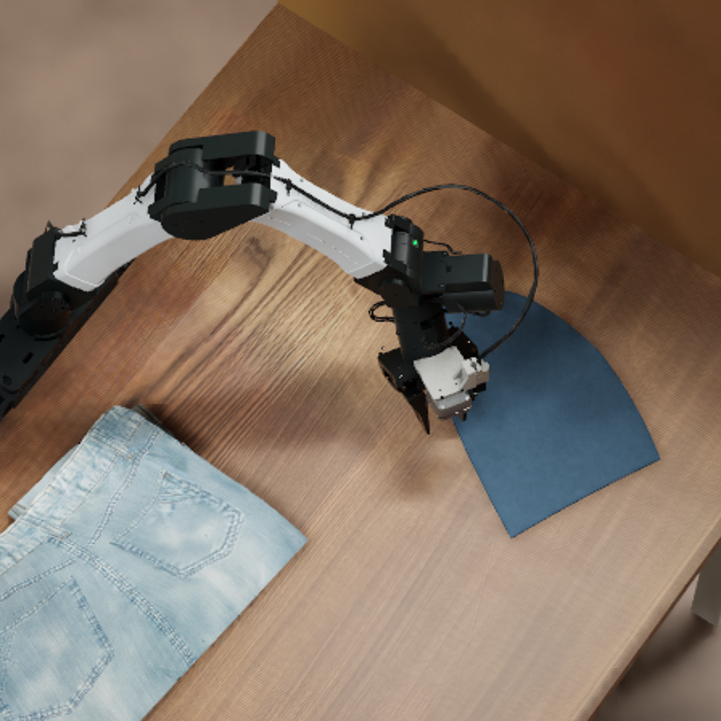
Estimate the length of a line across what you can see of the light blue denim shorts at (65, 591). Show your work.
Physical size ≈ 25.7 cm
Endpoints: (1, 532), (169, 688)
Size in the image = √((169 - 1)² + (688 - 532)²) = 229 px
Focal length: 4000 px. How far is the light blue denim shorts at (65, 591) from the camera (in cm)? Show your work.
Distance from the camera = focal length · physical size / size in the image = 4000 · 25.7 / 229 = 448.9 cm
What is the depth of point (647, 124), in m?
4.534
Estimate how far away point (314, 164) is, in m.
4.735
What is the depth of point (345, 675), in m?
4.477
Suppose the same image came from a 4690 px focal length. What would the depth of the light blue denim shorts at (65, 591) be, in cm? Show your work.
Distance from the camera = focal length · physical size / size in the image = 4690 · 25.7 / 229 = 526.3 cm
